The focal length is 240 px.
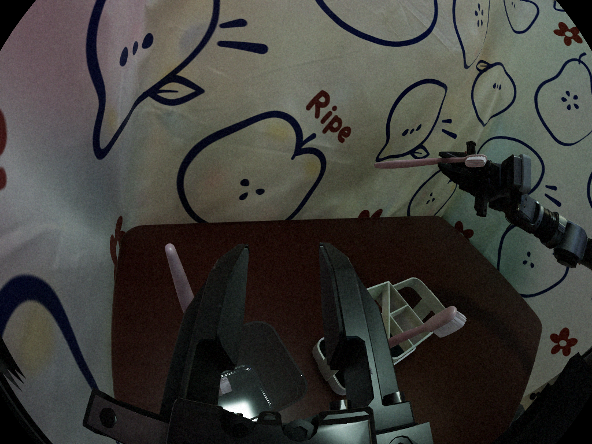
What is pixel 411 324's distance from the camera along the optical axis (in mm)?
218

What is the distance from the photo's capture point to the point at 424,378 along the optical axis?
25.6 cm

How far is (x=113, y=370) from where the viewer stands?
166mm

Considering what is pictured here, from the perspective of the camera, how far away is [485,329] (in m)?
0.359

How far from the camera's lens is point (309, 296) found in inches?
13.61

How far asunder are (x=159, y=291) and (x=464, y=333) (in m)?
0.535

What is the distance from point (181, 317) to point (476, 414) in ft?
1.521

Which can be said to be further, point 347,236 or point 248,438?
point 347,236

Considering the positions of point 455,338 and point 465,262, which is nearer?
point 455,338

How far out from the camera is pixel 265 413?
0.031 meters

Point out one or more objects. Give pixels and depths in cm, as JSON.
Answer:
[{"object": "toothbrush", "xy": [436, 324], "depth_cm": 12.2}]

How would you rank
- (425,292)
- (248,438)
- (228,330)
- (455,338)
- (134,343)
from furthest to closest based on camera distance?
(455,338)
(425,292)
(134,343)
(228,330)
(248,438)

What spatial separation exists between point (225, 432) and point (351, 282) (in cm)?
5.6

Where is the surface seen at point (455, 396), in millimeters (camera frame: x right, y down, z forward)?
(244, 267, 230)

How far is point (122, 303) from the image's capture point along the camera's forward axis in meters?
0.235

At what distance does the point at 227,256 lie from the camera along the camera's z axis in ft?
0.292

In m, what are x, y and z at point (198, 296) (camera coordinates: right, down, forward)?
(-0.034, 0.026, 0.074)

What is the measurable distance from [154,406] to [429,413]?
0.337m
